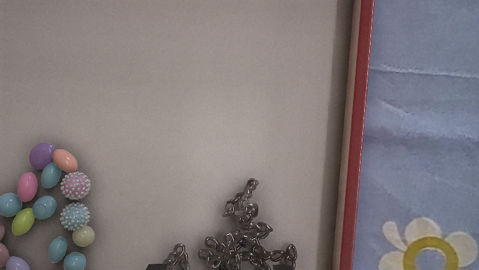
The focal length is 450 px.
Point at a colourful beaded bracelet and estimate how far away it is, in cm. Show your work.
Pixel: (68, 164)
Edges: (39, 143), (77, 199)
Size in pixels = sqrt((77 - 39)**2 + (199 - 143)**2) = 68 px
Physical size ~ 3.1 cm
Distance = focal length * physical size / size in pixels = 450 * 3.1 / 68 = 20.5 cm
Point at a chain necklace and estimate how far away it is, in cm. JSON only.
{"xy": [229, 248], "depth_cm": 20.2}
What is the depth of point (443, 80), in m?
0.21
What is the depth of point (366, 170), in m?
0.21
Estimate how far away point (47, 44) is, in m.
0.21
